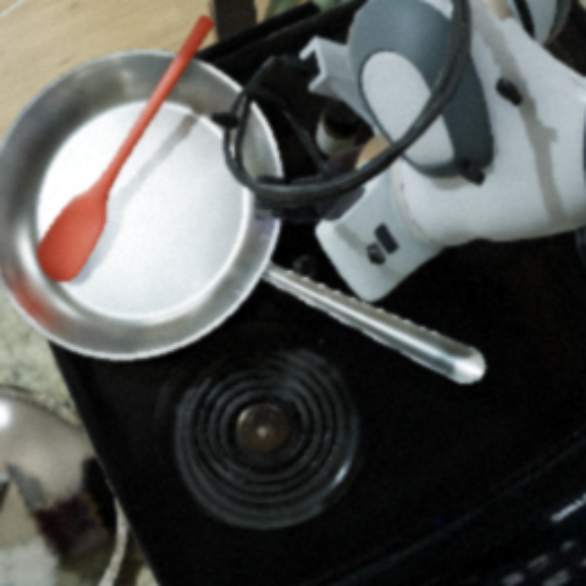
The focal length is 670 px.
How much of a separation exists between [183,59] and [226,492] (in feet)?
1.413

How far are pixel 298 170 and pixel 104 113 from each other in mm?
219

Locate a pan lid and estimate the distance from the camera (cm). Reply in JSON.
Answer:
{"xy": [7, 456], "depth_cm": 68.4}

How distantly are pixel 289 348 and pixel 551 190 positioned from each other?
1.249ft

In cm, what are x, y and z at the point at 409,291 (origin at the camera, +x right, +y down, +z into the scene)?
(12.1, 0.1, 69.1)

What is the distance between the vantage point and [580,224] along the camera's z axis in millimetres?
356

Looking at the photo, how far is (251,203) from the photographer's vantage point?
0.649m

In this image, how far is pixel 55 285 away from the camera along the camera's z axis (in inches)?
26.00

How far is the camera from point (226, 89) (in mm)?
628

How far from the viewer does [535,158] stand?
1.100 ft

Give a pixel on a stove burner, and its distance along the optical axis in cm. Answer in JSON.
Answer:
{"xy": [357, 431], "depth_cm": 66.7}

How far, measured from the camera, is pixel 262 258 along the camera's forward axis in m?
0.603

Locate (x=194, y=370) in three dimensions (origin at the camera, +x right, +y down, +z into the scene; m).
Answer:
(-0.097, 0.080, 0.668)

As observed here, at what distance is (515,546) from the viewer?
49.8 centimetres

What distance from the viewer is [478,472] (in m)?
0.669

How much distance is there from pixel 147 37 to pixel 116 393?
130.0 centimetres

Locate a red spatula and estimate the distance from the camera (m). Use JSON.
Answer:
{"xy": [82, 226], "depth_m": 0.646}
